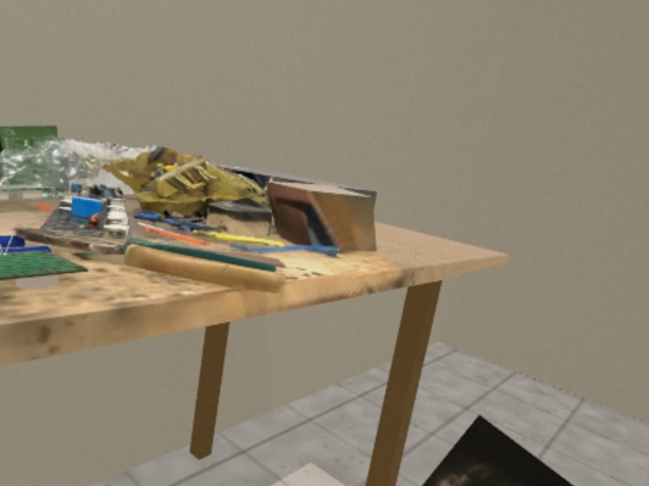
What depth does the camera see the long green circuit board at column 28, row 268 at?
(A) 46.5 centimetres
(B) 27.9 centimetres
(B)
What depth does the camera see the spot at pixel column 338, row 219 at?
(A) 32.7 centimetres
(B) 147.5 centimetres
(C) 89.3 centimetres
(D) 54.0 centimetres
(D)
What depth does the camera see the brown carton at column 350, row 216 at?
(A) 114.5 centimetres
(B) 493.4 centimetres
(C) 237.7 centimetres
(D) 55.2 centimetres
(D)
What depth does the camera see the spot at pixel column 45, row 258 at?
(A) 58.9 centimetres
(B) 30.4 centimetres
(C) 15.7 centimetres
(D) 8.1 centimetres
(B)
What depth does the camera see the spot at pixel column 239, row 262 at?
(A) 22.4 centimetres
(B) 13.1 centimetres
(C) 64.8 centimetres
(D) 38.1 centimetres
(D)
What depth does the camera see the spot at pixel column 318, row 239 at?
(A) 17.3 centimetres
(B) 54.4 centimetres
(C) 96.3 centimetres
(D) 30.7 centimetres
(B)
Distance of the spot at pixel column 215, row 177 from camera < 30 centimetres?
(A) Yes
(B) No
(B)
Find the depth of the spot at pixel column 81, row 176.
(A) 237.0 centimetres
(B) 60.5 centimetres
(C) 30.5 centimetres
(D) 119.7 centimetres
(B)
